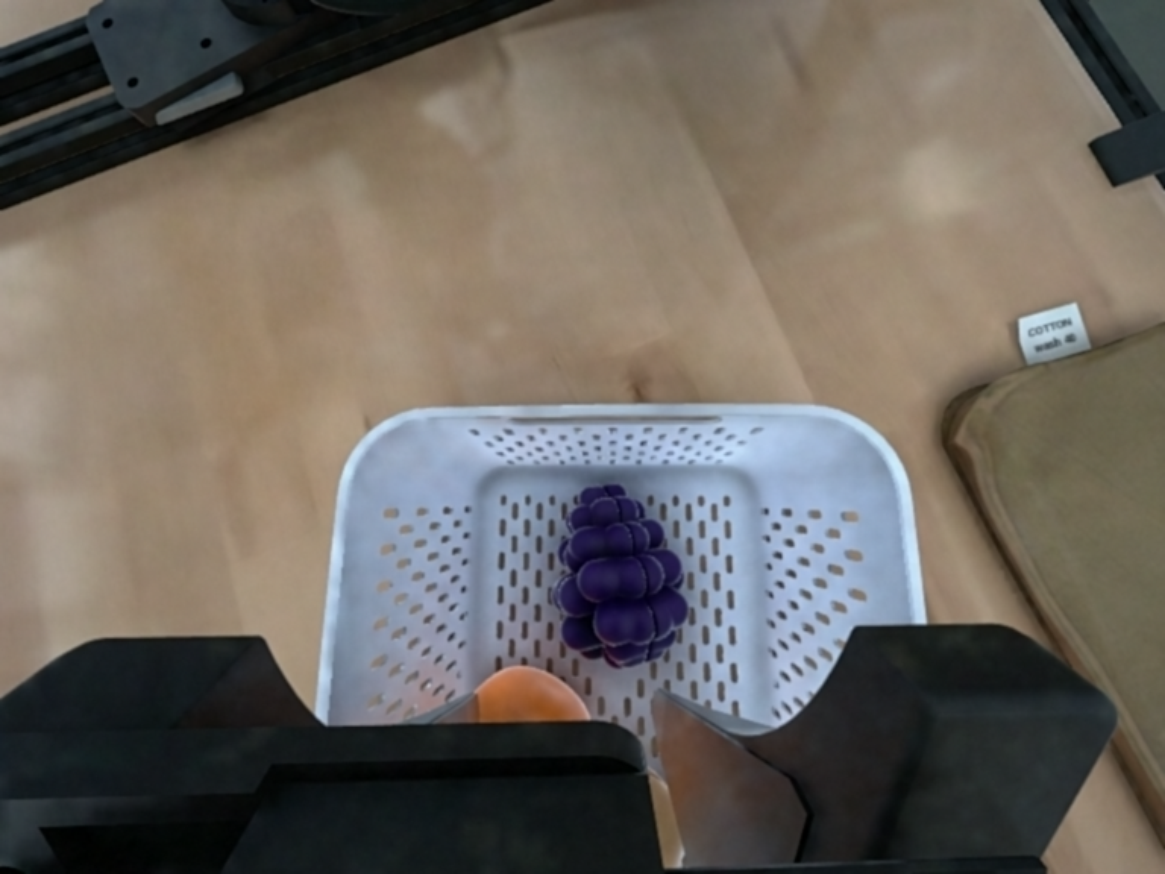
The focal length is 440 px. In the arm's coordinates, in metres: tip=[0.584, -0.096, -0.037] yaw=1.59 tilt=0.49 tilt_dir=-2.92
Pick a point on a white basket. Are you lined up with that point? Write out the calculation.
White basket: pixel (427, 457)
Going straight down, the gripper lands at: (577, 654)
Error right in the picture ≈ -0.047 m
Error up in the picture ≈ 0.080 m
Picture right, in the arm's axes = (cos(yaw), sin(yaw)) = (cos(1.59), sin(1.59)) = (-0.019, 1.000)
Picture up, in the arm's axes = (-sin(yaw), cos(yaw)) = (-1.000, -0.019)
Move = error right · picture right + error up · picture up = -0.047 · (-0.019, 1.000) + 0.080 · (-1.000, -0.019) = (-0.079, -0.049) m
Target = tip + move = (0.584, -0.096) + (-0.079, -0.049) = (0.505, -0.145) m
Distance to move = √((-0.079)² + (-0.049)²) = 0.093 m
Lined up (within 0.02 m)? 0.093 ≥ 0.02, so no
